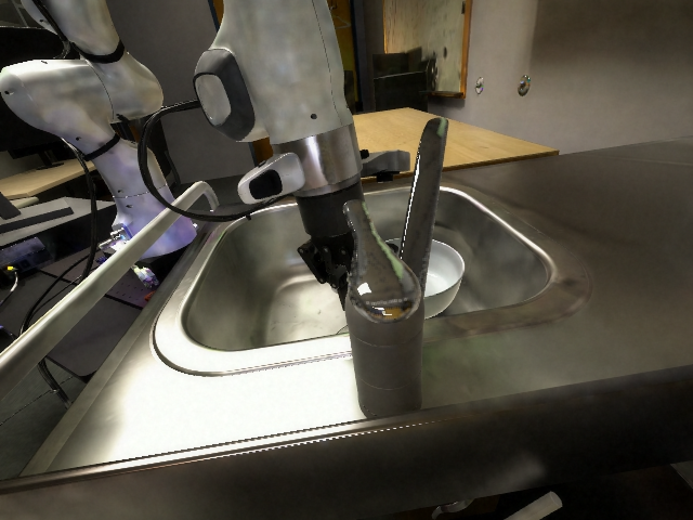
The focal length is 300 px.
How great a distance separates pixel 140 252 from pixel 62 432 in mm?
193

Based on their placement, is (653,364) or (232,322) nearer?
(653,364)

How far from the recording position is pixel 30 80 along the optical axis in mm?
477

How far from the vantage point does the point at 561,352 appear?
0.740ft

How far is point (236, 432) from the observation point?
0.664 ft

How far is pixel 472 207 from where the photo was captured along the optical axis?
0.477 metres

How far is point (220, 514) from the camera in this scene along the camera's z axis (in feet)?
0.505

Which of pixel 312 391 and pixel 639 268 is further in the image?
pixel 639 268

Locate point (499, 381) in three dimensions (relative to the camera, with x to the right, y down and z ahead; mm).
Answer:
(109, 87, 211)

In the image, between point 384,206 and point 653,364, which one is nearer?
point 653,364

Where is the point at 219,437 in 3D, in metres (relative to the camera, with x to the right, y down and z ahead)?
(-0.086, 0.120, 0.201)

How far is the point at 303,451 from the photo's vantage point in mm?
131

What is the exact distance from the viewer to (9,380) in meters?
0.200

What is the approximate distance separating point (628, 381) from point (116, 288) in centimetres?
84.1

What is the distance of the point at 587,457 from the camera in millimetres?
164

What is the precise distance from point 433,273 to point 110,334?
61.6cm

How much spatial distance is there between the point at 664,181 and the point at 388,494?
61.0 cm
